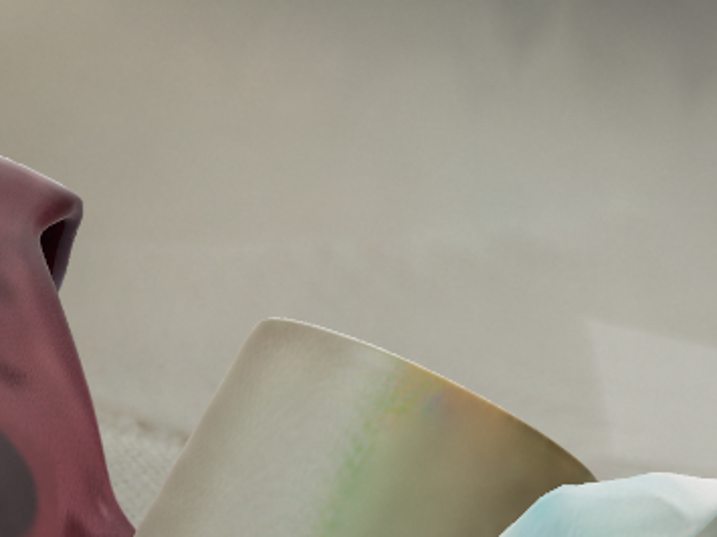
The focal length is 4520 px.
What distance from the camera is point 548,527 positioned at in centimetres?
66.6

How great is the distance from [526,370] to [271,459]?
0.683ft

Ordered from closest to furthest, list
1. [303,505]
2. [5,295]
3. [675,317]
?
[303,505]
[5,295]
[675,317]

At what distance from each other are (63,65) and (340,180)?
2.71 inches

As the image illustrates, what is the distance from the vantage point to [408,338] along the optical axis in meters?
1.032

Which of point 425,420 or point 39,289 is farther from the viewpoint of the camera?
point 39,289

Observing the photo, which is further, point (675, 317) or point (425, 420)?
point (675, 317)

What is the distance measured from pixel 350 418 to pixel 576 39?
0.220 m

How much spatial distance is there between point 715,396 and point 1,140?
17.2 centimetres

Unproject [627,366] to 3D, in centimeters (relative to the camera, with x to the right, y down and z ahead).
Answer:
(6.0, 2.2, 101.8)

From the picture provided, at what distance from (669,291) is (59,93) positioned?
0.146 meters

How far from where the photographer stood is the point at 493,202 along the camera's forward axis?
40.62 inches

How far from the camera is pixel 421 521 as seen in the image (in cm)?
81.8

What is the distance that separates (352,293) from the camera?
3.397 feet

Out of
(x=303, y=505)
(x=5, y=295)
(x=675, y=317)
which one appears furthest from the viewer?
(x=675, y=317)

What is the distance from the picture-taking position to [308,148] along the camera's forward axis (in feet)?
3.403

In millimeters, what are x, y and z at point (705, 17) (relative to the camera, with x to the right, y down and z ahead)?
(77, -56, 1008)

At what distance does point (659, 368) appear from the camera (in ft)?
3.330

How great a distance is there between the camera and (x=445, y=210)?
103.4cm

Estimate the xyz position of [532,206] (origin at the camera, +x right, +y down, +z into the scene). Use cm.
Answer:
(4.0, -1.4, 102.9)

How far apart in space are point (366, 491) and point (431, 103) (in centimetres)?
23.0

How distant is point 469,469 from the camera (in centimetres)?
82.2

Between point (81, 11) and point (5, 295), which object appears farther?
point (81, 11)
